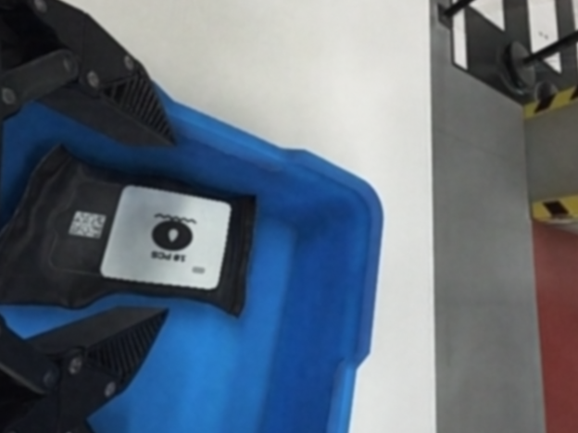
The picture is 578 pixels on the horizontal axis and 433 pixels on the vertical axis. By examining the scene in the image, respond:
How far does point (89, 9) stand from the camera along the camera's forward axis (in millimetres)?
248

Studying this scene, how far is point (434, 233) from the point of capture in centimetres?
151.8

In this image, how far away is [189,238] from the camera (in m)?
0.22

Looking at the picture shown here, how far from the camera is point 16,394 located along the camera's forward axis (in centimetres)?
10.2

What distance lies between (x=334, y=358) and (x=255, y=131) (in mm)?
187

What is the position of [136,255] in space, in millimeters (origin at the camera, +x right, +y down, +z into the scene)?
(-86, 23, 205)

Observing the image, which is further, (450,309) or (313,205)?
(450,309)

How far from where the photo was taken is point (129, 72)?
13.8cm

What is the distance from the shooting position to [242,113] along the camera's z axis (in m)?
0.29

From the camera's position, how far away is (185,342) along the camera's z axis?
0.793 feet

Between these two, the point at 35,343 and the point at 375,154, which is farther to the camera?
the point at 375,154

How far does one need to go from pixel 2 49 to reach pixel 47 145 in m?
0.12

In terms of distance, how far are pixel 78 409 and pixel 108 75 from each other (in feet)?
0.36

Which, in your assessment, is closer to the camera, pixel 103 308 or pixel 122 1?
pixel 103 308

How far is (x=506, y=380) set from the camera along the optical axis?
1618 mm

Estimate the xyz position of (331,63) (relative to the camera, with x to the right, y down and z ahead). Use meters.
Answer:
(0.044, -0.153, 0.345)

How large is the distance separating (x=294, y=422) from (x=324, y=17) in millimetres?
362
